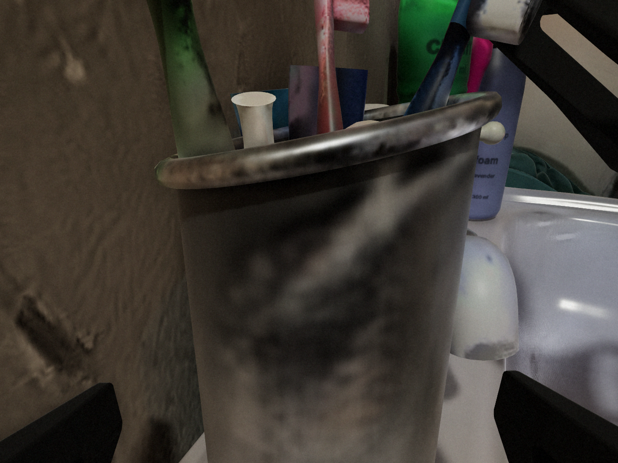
Input: Based on the hand-eye camera, up or down to aim at the pink toothbrush @ <358, 18>?
[1] down
[2] up
Output: 2
Input: Looking at the image, does the pink toothbrush @ <358, 18> sit to the right of the end effector?
[1] No
[2] Yes
Output: 2
Input: How far ahead of your fingertips is the pink toothbrush @ <358, 18>, counting only the way the gripper faces?
[1] 0.063 m
[2] 0.035 m
Output: 1
